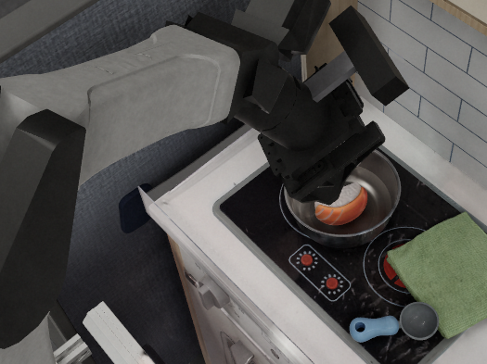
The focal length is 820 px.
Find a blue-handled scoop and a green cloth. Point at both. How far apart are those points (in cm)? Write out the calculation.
Blue-handled scoop: pixel (423, 319), depth ≈ 80.0 cm
Green cloth: pixel (447, 253), depth ≈ 83.6 cm
Offset in the image plane ≈ 6.8 cm
Depth offset = 83.6 - 80.0 = 3.6 cm
Distance = sqrt(offset in the image plane^2 + depth offset^2) = sqrt(6.8^2 + 3.6^2) = 7.7 cm
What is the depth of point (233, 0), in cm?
94.1
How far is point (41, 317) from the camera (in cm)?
45.6
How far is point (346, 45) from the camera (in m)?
0.706
